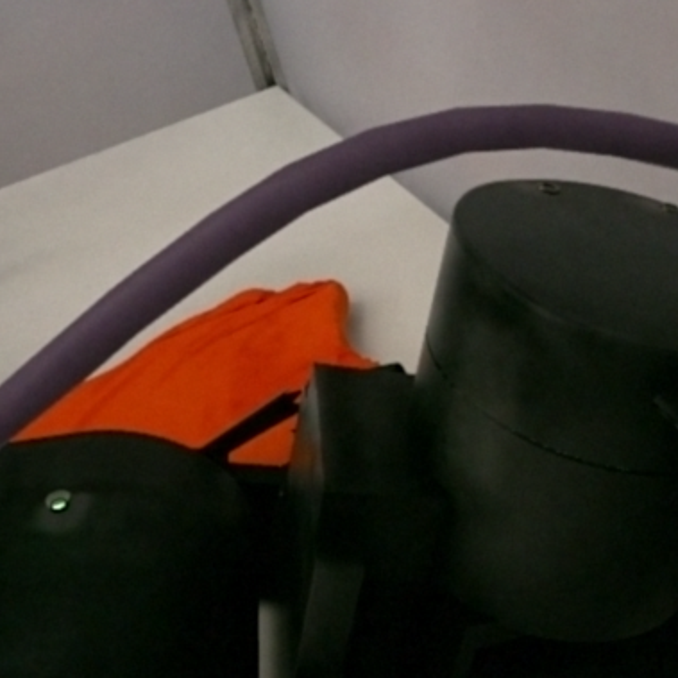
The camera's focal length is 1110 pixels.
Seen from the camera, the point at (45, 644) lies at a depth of 0.17 meters.
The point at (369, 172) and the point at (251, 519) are 0.11 meters apart.
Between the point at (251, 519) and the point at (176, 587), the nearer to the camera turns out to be the point at (176, 587).
